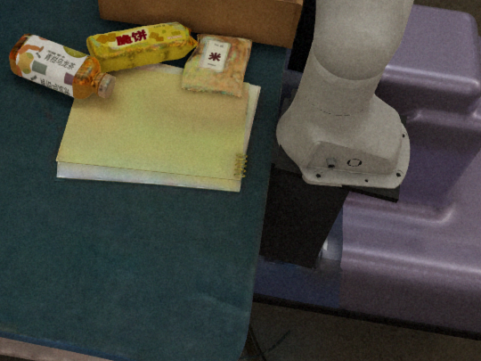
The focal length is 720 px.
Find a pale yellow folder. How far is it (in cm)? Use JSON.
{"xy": [151, 135], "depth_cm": 119.2}
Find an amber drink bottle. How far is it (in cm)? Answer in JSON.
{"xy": [85, 68], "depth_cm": 118.8}
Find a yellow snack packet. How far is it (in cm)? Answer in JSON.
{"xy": [142, 38], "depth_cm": 125.5}
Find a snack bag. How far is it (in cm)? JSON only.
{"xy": [219, 65], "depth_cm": 126.6}
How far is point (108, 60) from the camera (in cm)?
123.0
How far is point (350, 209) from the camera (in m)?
1.546
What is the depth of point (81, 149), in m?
1.166
